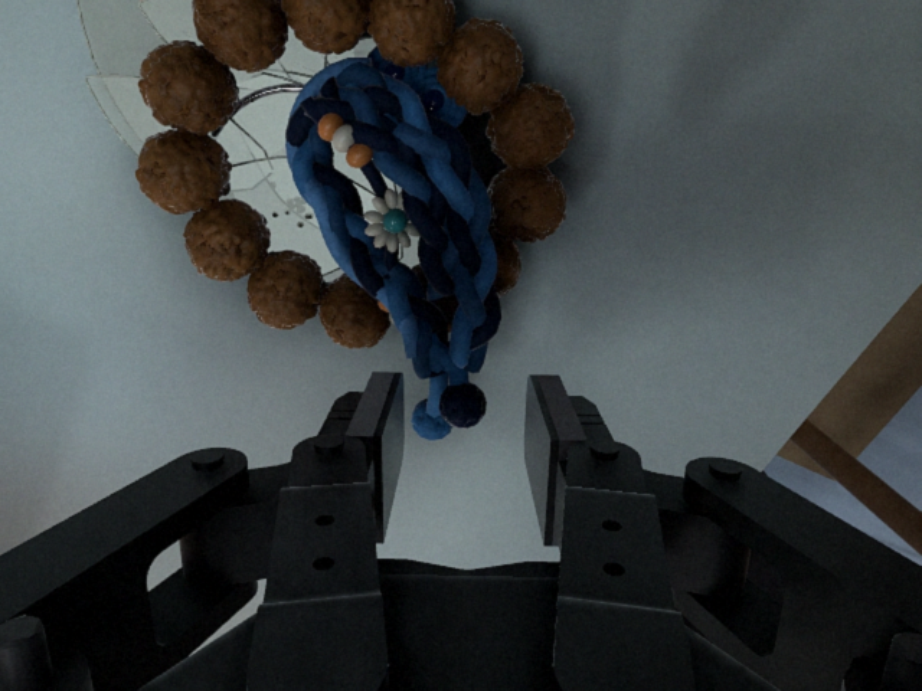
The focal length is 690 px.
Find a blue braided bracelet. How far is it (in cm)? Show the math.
Pixel: (447, 222)
Endpoints: (339, 60), (483, 360)
Apparent size = sqrt((483 - 339)^2 + (360 - 60)^2) = 333 px
Actual size: about 7.4 cm
Depth = focal length * actual size / apparent size = 690 * 7.4 / 333 = 15.3 cm
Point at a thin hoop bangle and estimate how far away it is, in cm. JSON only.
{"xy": [249, 100], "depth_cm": 15.8}
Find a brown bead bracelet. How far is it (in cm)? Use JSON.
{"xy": [523, 120], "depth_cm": 15.2}
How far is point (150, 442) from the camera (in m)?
0.207
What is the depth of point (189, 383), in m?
0.198
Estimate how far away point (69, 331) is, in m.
0.188
